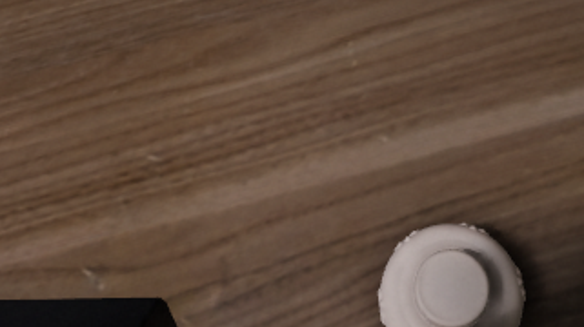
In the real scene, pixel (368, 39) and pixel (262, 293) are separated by 4.9 inches, point to point.
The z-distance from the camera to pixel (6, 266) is 10.4 inches.
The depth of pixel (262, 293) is 9.1 inches.
